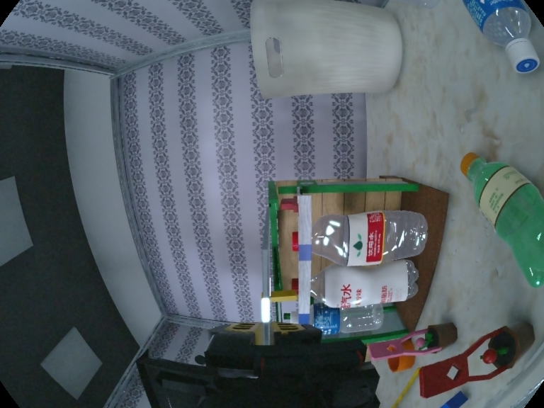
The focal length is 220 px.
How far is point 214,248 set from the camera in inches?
34.12

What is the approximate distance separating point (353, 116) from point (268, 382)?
2.451ft

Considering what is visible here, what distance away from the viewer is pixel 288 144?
71.8 centimetres

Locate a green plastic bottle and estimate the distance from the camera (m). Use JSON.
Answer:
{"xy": [523, 233], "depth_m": 0.088}

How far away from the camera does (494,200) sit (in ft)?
0.41

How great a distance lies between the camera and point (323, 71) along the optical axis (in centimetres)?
37.3

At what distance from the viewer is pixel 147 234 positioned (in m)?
0.89

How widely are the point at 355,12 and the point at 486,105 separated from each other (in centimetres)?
31.0

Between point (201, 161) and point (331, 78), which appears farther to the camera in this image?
point (201, 161)

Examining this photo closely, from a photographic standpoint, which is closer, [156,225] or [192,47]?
[192,47]

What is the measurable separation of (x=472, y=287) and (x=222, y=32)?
0.87m

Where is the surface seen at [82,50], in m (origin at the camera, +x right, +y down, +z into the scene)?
(-0.597, -0.483, 0.400)

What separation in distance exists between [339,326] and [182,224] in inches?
28.11

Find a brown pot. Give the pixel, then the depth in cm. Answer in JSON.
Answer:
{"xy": [443, 333], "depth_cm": 20.4}

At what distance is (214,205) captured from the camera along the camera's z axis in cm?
81.1

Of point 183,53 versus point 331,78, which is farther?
point 183,53

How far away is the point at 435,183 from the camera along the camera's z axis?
29.5 centimetres

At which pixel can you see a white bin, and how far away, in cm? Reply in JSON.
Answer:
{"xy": [346, 63], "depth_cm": 35.1}

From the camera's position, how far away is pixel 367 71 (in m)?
0.36

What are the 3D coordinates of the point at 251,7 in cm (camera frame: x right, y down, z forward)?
(-3.9, -38.1, 31.4)
